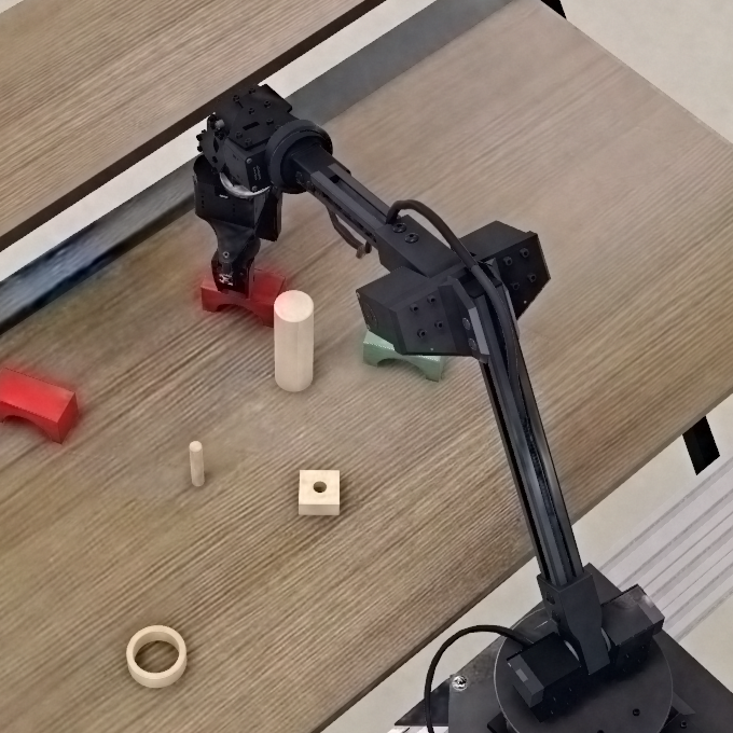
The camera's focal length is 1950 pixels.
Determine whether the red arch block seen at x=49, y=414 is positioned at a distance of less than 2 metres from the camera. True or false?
true
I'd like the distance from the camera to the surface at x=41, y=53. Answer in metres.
1.49 metres
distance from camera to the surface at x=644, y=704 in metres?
1.26 metres
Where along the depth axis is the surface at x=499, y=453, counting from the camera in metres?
1.45 metres
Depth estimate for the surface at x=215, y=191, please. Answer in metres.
1.40 metres
